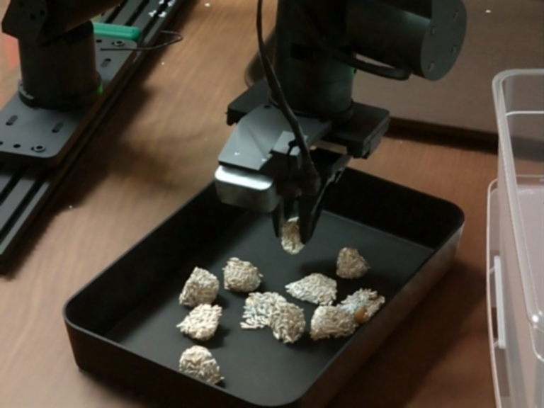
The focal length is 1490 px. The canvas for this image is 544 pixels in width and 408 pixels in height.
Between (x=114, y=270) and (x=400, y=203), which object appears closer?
(x=114, y=270)

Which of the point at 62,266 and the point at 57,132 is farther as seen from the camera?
the point at 57,132

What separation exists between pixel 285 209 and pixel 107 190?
7.01 inches

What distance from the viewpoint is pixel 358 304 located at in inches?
41.31

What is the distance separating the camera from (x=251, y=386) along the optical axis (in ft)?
3.245

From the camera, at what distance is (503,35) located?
4.602ft

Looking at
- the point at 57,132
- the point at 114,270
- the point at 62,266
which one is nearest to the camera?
the point at 114,270

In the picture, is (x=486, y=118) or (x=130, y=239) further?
(x=486, y=118)

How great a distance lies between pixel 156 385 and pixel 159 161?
0.307 meters

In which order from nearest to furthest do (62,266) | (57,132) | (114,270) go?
(114,270), (62,266), (57,132)

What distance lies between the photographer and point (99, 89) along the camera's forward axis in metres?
1.234

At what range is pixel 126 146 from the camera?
1.248 m

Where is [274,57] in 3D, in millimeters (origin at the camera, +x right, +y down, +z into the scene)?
(2, -101, 1023)

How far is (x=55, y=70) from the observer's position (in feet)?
3.929

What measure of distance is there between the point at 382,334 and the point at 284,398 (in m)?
0.087

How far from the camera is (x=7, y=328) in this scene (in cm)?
104.7

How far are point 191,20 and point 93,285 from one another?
484mm

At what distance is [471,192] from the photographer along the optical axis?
119.0cm

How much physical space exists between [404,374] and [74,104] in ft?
1.250

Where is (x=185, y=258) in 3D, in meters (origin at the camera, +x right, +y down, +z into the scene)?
(-0.064, 0.040, 1.105)

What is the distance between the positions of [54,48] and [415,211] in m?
0.317

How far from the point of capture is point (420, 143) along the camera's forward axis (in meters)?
1.251

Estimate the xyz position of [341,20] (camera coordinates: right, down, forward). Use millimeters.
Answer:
(46, -122, 990)
